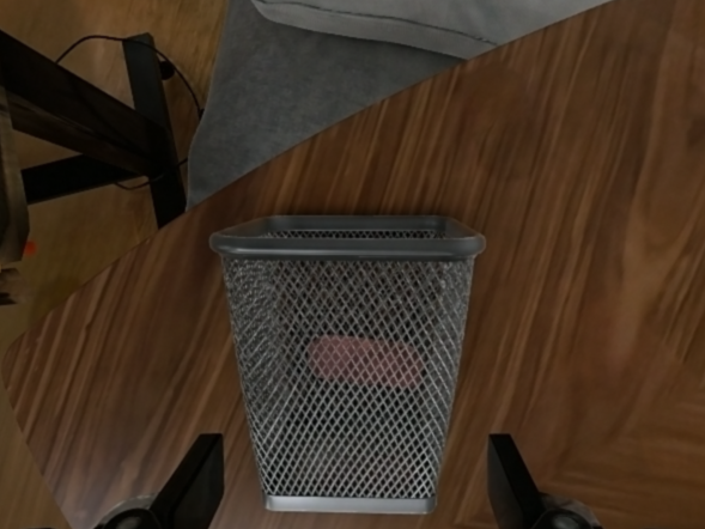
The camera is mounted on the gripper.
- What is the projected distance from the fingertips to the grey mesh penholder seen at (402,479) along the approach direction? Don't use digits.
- Three centimetres.
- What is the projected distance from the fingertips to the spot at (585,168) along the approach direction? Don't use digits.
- Ten centimetres.
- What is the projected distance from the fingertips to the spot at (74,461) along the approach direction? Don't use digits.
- Eight centimetres.
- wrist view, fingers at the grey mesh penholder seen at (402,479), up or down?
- Down.
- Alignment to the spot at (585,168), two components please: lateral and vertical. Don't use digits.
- Twelve centimetres to the right and ten centimetres up.
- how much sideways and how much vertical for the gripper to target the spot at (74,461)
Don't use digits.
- Fifteen centimetres to the left and six centimetres down.
